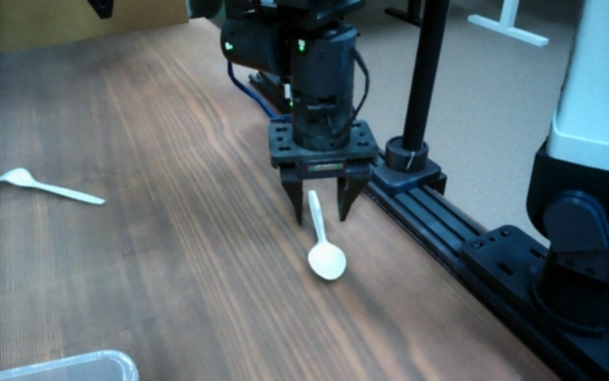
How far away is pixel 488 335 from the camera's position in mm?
432

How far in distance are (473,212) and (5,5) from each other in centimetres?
150.3

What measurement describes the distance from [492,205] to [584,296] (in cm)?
152.8

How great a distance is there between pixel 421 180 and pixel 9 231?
0.472 m

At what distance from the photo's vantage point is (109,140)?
725mm

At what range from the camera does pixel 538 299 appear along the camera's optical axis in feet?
1.289

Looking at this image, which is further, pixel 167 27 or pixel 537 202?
pixel 167 27

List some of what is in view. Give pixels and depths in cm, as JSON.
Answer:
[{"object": "white spoon", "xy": [323, 255], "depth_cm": 51.2}]

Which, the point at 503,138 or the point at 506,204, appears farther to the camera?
the point at 503,138

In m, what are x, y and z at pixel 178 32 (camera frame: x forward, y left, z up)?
(1.132, 0.288, 0.359)

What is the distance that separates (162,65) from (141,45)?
0.456 ft

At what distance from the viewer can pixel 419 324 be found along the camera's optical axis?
44.3 centimetres

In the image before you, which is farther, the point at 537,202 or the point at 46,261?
the point at 46,261

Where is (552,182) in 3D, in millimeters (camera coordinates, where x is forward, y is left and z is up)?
(330, -165, 6)

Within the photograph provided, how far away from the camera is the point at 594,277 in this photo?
333 millimetres

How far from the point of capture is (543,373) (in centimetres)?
40.0

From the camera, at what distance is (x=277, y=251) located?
0.524 m

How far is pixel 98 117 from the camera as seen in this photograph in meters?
0.789
